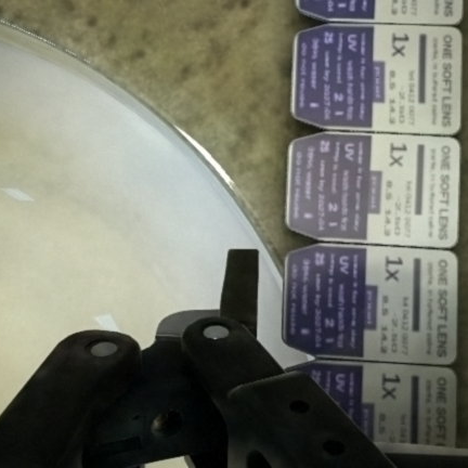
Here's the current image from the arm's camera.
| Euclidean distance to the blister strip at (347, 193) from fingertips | 2.5 cm |
